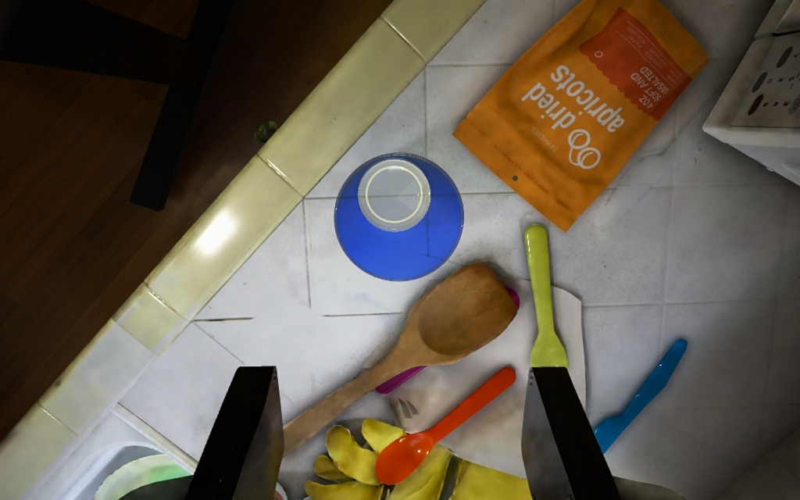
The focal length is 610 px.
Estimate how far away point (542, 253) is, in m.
0.546
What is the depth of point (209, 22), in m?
1.234
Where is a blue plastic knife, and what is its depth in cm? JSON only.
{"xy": [612, 425], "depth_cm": 59.1}
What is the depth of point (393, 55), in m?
0.509
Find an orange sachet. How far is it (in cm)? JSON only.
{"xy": [608, 68], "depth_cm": 48.3}
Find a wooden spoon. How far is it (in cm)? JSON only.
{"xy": [466, 291], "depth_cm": 54.4}
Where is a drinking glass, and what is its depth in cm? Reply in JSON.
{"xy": [380, 210], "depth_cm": 53.1}
